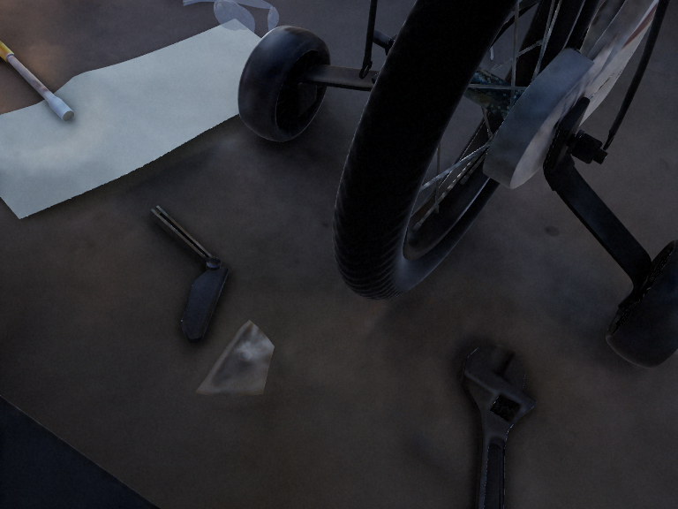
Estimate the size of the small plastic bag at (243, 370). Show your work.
Actual size ≈ 5.8 cm
Endpoints: (225, 397), (267, 337)
Size in the image = √((267 − 225)² + (397 − 337)²) = 73 px
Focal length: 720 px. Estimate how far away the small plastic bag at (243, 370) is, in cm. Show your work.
Depth = focal length × actual size / size in the image = 720 × 5.8 / 73 = 57.2 cm
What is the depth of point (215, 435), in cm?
51.4
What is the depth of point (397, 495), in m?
0.508
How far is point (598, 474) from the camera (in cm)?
54.1
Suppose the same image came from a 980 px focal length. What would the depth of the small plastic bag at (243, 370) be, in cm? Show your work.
Depth = focal length × actual size / size in the image = 980 × 5.8 / 73 = 77.9 cm
